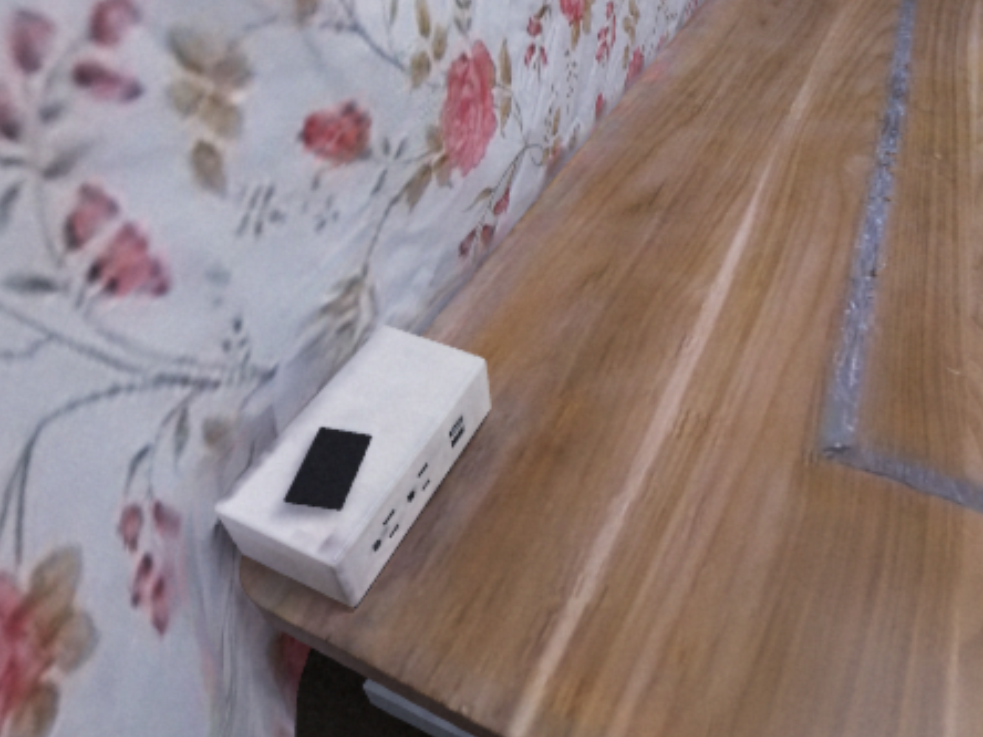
What is the length of the white power strip at pixel 335,470 at its widest or tallest, whichever is longer (cm)?
Answer: 14.2cm
Width across the white power strip at pixel 335,470, please. Use cm.
Answer: 8.1cm
